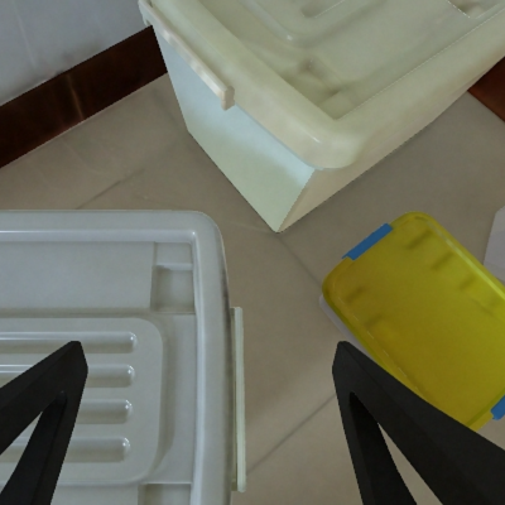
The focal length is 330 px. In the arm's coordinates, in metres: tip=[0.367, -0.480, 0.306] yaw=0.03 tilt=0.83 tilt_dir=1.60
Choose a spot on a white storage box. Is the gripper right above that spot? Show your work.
White storage box: pixel (240, 487)
Going straight down, the gripper lands at: (219, 356)
Error right in the image ≈ 0.020 m
Error up in the image ≈ -0.110 m
Image right, in the arm's axes = (cos(yaw), sin(yaw)) = (cos(0.03), sin(0.03)) = (1.000, 0.030)
Image up, in the arm's axes = (-sin(yaw), cos(yaw)) = (-0.030, 1.000)
Move = error right × image right + error up × image up = 0.020 × (1.000, 0.030) + (-0.110) × (-0.030, 1.000) = (0.023, -0.109) m
Goal = tip + move = (0.367, -0.480) + (0.023, -0.109) = (0.390, -0.589) m
Distance to move = √(0.023² + (-0.109)²) = 0.111 m
Lined up (within 0.02 m)? 0.111 ≥ 0.02, so no
